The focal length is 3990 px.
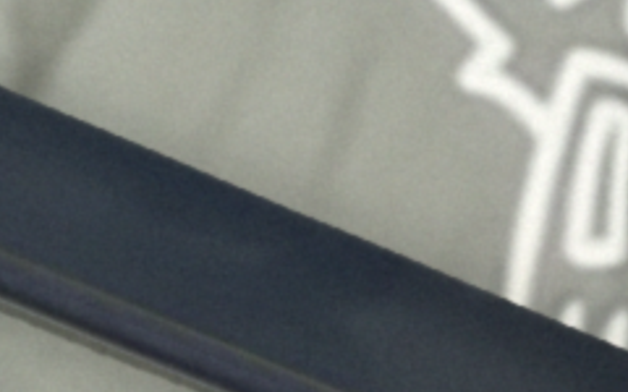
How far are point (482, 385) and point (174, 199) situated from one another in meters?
0.067

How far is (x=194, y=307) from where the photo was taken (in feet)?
2.429

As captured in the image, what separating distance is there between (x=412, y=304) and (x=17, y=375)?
7.6 centimetres

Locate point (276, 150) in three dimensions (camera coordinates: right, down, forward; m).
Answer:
(-0.007, -0.009, 0.773)

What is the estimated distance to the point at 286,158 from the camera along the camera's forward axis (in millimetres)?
773

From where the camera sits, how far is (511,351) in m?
0.748

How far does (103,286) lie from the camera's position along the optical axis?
0.739m

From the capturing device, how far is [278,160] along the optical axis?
30.42 inches

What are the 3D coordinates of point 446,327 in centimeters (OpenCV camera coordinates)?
(2.5, 2.5, 74.8)

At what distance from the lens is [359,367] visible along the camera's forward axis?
29.19 inches

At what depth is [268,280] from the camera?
2.445 ft

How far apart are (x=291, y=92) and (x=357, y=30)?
1.9cm

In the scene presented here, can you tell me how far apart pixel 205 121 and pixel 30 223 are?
1.93 inches

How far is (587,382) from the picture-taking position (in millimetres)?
748

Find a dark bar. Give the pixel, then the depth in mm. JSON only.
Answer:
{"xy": [218, 296], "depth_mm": 742}
